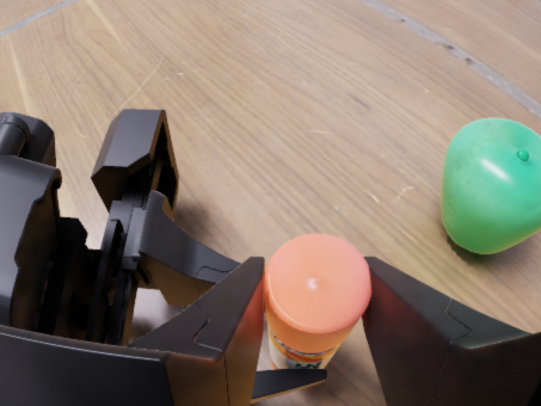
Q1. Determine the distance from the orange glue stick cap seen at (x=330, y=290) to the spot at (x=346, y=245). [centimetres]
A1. 1.3 cm

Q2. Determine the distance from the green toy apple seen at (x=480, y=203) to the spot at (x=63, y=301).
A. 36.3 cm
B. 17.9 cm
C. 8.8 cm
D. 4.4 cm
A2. B

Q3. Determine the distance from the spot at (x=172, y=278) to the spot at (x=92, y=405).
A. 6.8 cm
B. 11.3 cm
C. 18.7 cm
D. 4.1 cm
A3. B

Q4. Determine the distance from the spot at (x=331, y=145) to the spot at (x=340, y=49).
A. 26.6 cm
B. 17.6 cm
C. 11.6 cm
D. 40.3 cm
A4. C

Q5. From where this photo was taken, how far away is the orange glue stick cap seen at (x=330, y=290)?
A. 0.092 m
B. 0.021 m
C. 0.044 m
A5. A

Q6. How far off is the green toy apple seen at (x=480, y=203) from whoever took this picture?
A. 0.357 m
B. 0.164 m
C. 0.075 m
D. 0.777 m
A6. B

